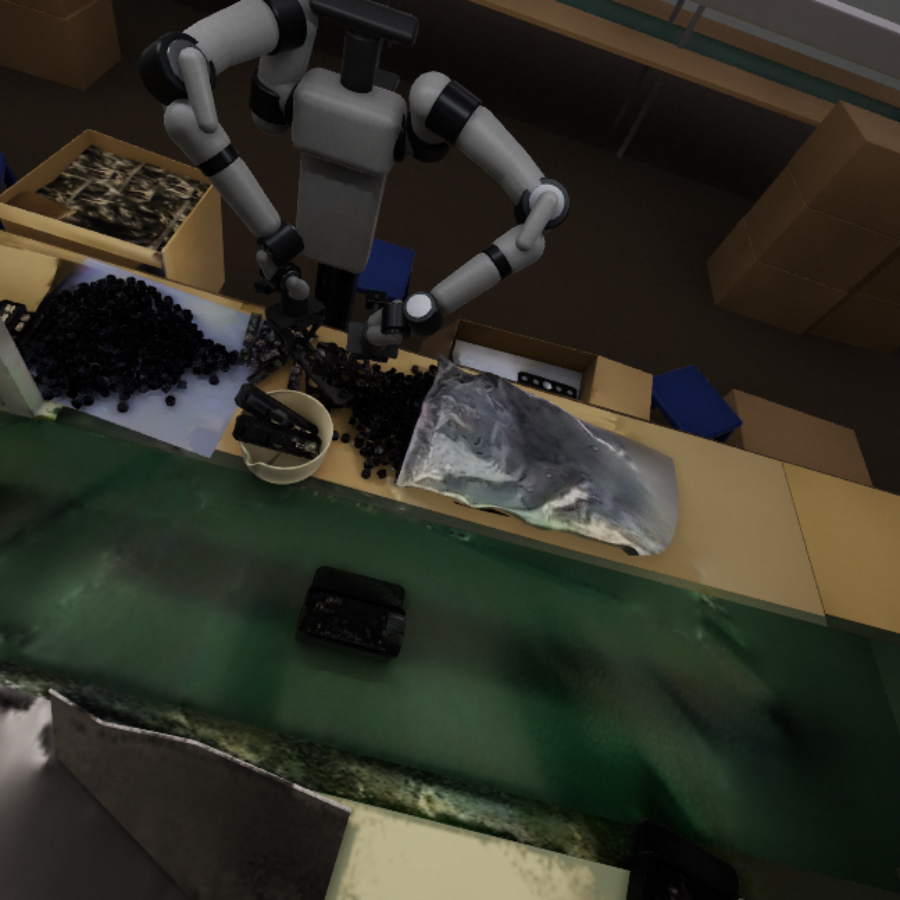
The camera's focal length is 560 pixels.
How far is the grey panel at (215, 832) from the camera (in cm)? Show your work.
Physical span ≈ 39.0 cm
Opposite edges: (66, 767), (328, 882)
Apparent span = √((328 - 66)² + (882 - 767)²) = 286 px
Distance = focal length · physical span / apparent span = 560 · 39.0 / 286 = 76.4 cm
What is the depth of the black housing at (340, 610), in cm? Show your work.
Physical span ≈ 17.5 cm
Opposite edges: (304, 601), (405, 627)
Apparent span = √((405 - 304)² + (627 - 601)²) = 104 px
Distance = focal length · physical span / apparent span = 560 · 17.5 / 104 = 94.2 cm
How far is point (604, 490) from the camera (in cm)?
116.5
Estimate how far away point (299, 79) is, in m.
1.03
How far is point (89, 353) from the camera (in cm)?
111.3
